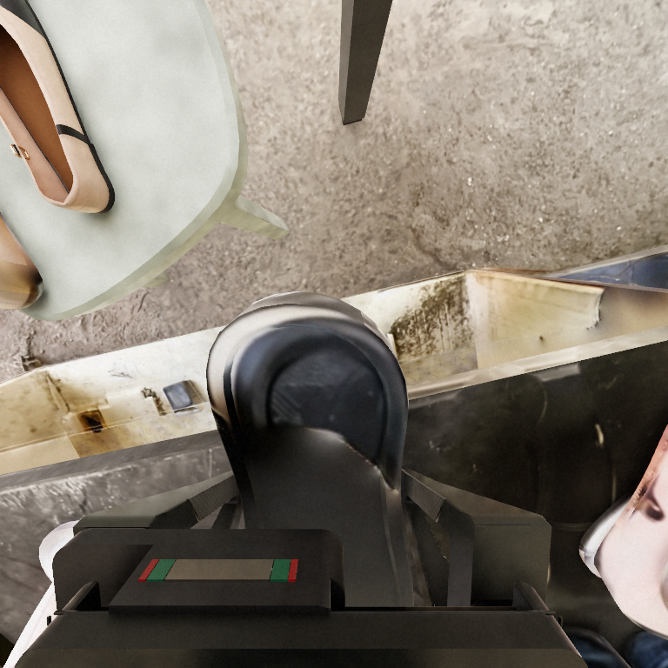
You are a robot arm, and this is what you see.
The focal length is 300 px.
Query: Point 633,663 vs point 450,592, which is nearer the lens?
Result: Point 450,592.
Query: Checking: how far is point 434,504 from my camera right now? (in mm)
Result: 104mm.
Query: Please identify which of point 385,346 and point 149,572 is nearest the camera.
Result: Point 149,572.
Query: Along the viewing direction, how far away is point 296,548? (in mm)
Result: 71mm.
Query: Need depth of point 42,137 from the camera. (in mm)
Result: 277mm.
Query: Point 296,548 is how far from point 450,592? (in mm)
Result: 59mm.
